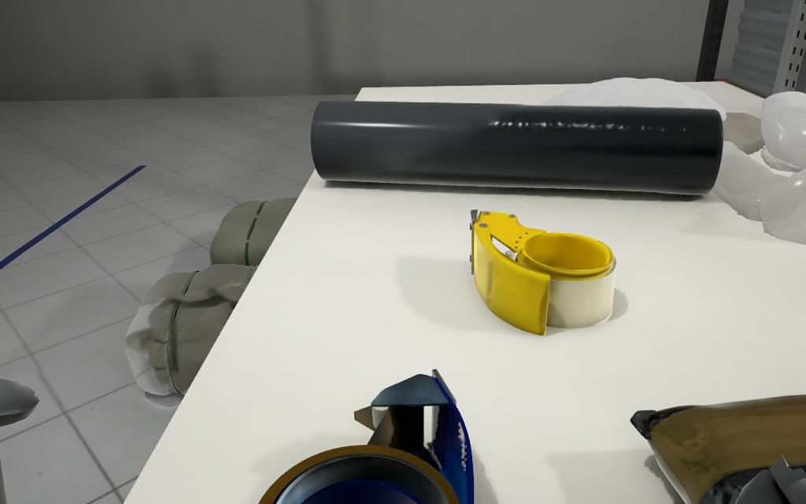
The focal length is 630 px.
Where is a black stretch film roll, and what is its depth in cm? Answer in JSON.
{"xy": [350, 146], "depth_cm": 81.1}
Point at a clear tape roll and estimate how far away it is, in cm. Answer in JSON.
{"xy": [571, 313], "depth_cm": 51.2}
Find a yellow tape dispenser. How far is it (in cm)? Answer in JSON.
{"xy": [530, 296], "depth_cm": 50.0}
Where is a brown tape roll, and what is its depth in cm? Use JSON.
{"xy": [401, 469], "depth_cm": 30.9}
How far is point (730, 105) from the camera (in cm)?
124.7
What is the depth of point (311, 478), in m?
0.304
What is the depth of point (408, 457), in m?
0.313
